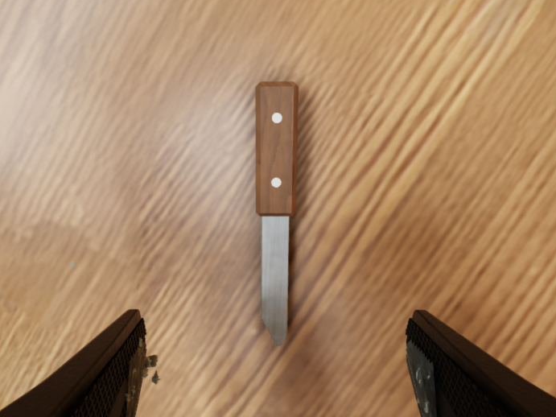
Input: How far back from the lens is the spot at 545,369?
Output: 17.5 cm
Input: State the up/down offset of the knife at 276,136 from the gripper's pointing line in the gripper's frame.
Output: 3.4 cm up
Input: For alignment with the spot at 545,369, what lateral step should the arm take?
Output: 13.1 cm right
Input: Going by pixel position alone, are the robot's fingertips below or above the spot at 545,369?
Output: above
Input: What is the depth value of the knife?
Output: 14.7 cm
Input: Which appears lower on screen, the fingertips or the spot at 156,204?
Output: the fingertips
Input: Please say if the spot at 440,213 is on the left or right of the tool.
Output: right
